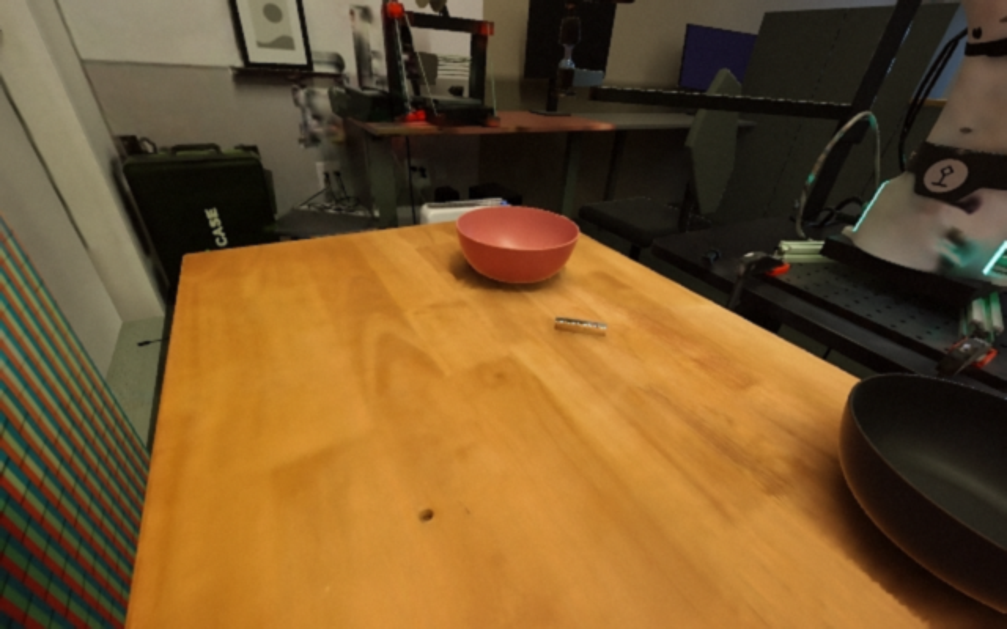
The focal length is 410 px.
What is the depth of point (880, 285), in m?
0.581
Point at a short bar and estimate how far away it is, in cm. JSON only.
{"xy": [578, 327], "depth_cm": 45.5}
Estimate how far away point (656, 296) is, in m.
0.548
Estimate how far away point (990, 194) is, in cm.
46.7
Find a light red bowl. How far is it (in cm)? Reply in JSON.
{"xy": [518, 246], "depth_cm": 63.9}
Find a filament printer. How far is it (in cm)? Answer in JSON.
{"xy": [368, 107], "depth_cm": 165.0}
